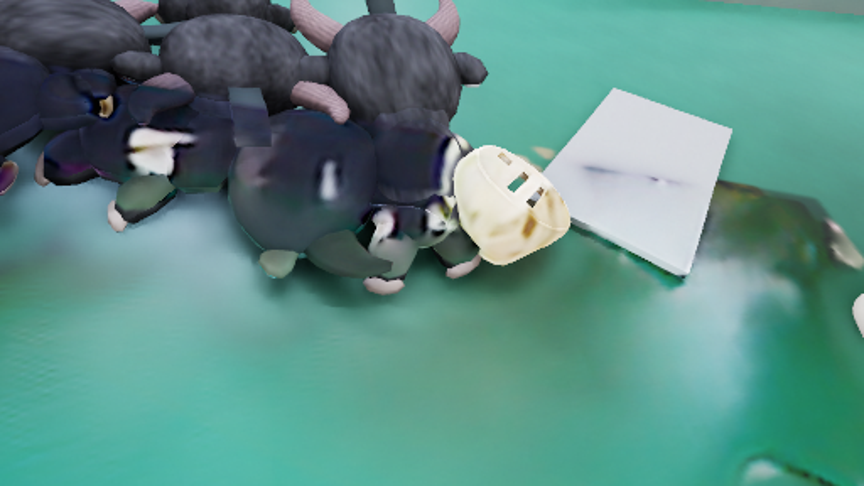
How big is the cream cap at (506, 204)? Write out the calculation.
Actual size: about 5.0 cm
Endpoints: (471, 152), (536, 249)
Size in the image = sqrt((536 - 471)^2 + (249 - 152)^2) = 117 px
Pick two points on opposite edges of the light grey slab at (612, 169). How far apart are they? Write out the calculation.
Actual size: about 8.7 cm
Endpoints: (560, 151), (708, 203)
Size in the image = sqrt((708 - 560)^2 + (203 - 151)^2) = 157 px
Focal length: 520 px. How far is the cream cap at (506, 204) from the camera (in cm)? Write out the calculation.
Depth = focal length * actual size / size in the image = 520 * 5.0 / 117 = 22.2 cm
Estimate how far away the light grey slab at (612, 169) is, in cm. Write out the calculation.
Depth = focal length * actual size / size in the image = 520 * 8.7 / 157 = 28.8 cm
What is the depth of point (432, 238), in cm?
21.9
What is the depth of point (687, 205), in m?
0.286
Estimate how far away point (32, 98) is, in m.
0.200
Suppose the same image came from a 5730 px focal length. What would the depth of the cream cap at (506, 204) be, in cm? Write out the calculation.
Depth = focal length * actual size / size in the image = 5730 * 5.0 / 117 = 244.9 cm
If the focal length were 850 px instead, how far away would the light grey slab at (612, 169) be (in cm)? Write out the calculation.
Depth = focal length * actual size / size in the image = 850 * 8.7 / 157 = 47.1 cm
